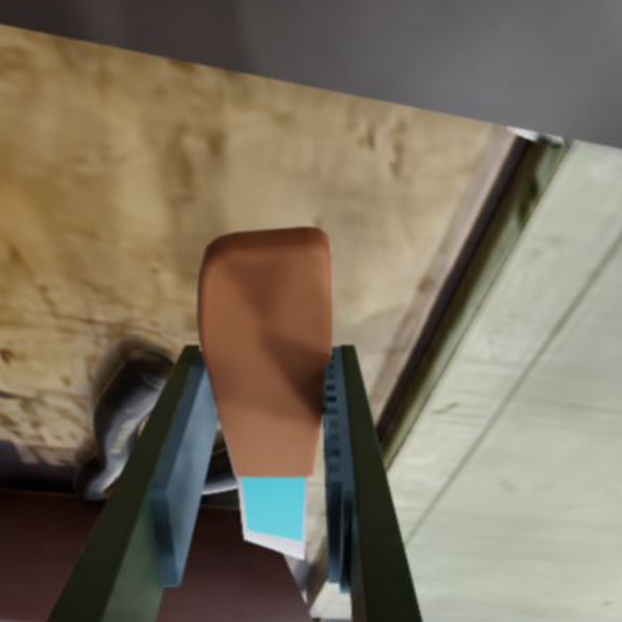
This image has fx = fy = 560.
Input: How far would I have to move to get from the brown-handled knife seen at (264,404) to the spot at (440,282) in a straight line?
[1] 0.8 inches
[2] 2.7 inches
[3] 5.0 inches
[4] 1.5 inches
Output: 3
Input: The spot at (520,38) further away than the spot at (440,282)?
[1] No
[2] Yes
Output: 1
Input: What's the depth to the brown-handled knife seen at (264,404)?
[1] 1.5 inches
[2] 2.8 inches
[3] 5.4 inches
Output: 3
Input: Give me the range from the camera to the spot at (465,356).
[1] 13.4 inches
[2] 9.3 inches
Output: 2
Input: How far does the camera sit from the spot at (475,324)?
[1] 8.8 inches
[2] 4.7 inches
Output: 1
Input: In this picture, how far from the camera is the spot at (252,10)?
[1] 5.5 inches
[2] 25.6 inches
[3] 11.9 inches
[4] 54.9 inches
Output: 1
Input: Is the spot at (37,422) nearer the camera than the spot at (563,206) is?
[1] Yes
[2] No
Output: 2
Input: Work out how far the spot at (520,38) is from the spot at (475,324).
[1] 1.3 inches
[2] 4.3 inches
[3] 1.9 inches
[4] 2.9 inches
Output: 2
